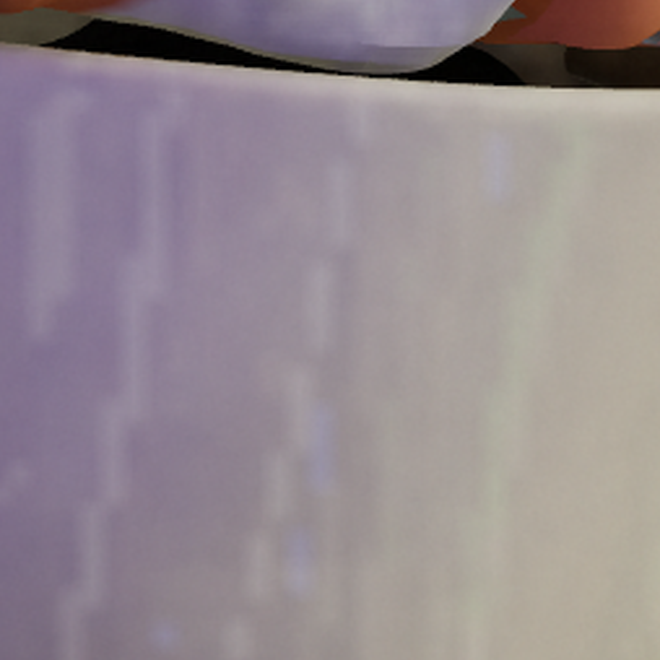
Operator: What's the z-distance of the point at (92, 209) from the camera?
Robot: 28.8 centimetres
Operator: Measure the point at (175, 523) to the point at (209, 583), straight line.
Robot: 1.7 centimetres
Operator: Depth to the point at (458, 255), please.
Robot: 31.5 centimetres
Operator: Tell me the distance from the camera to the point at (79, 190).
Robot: 28.6 centimetres
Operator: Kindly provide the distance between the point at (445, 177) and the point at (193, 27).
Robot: 6.0 centimetres
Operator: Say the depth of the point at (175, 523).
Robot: 31.7 centimetres
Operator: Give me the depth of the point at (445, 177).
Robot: 30.7 centimetres
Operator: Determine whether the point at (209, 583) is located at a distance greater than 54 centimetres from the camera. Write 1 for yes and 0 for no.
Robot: 0
